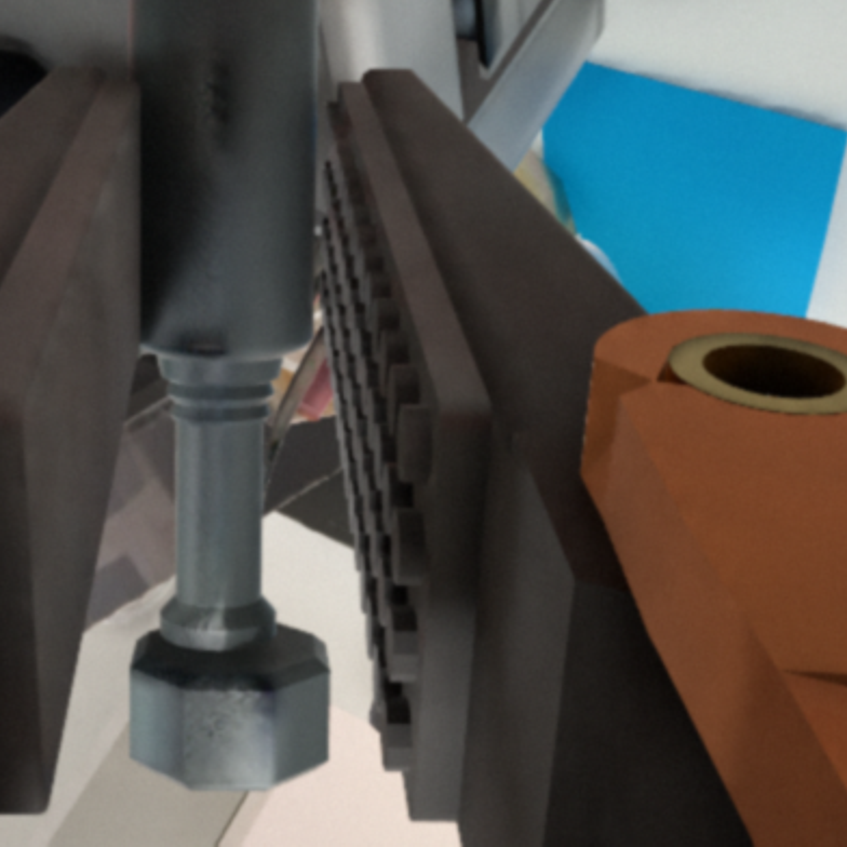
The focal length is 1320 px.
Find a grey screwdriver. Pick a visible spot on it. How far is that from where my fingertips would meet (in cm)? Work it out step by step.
Where the fingertips would meet: at (233, 204), depth ≈ 11.0 cm
Grey screwdriver: at (223, 145), depth ≈ 10.2 cm
Forward = object depth - fingertip depth = 10.2 - 11.0 = -0.8 cm
Right of the fingertips ≈ -0.1 cm
Down from the fingertips ≈ -0.4 cm
Total distance = sqrt(forward^2 + right^2 + down^2) = sqrt((-0.8)^2 + (-0.1)^2 + (-0.4)^2) = 0.9 cm
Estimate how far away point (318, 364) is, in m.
0.216
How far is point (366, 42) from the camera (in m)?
0.180
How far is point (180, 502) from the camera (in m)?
0.111
